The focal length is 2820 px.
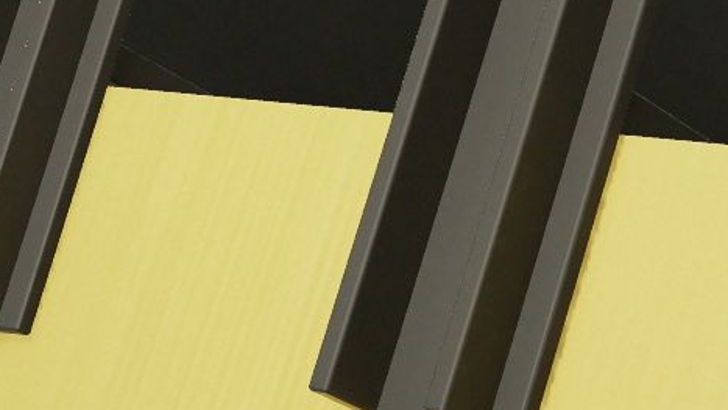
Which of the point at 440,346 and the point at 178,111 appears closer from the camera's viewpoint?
the point at 440,346

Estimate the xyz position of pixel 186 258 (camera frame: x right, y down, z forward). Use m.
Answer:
(-0.043, 0.013, 0.687)

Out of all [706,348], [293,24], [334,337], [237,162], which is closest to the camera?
[706,348]

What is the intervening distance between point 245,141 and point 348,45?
1.675ft

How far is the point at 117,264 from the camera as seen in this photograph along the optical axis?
704mm

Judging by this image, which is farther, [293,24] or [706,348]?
[293,24]

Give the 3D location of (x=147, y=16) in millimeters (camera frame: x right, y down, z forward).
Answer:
(-86, -75, 1119)

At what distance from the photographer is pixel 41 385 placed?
70.6 cm

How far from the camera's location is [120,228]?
0.708 metres

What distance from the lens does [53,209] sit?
0.720 meters

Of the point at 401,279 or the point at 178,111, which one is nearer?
the point at 401,279

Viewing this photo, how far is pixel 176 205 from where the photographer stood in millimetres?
697

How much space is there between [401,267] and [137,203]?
0.358 feet

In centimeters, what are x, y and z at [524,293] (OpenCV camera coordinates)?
(3.4, 1.9, 60.0)

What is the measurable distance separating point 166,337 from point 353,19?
0.527 m

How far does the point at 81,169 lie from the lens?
726 millimetres

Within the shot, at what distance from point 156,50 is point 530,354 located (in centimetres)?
55.1

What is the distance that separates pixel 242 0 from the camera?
1.152m

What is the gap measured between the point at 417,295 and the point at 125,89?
0.137 m

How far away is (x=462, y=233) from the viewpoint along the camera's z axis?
24.40 inches

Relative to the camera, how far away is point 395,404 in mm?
615

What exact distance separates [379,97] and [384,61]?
16 mm

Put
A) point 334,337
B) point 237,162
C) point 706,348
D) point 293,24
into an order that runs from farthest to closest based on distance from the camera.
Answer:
point 293,24
point 237,162
point 334,337
point 706,348
